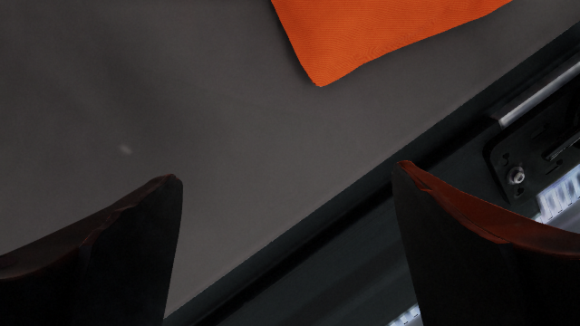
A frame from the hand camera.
> Assess if pixel (246, 274) is at a larger distance from the camera than pixel (449, 219). Return a boolean.
true
> Which one is deeper in the image, pixel (326, 197) or pixel (334, 39)?
pixel (326, 197)
> In terms of distance to the camera, which is greater: pixel (453, 211) or pixel (316, 28)?
pixel (316, 28)
> Looking at this photo, what's the depth of pixel (372, 292)? A rough figure will do. Say it as you would aloud.
thirty-seven centimetres
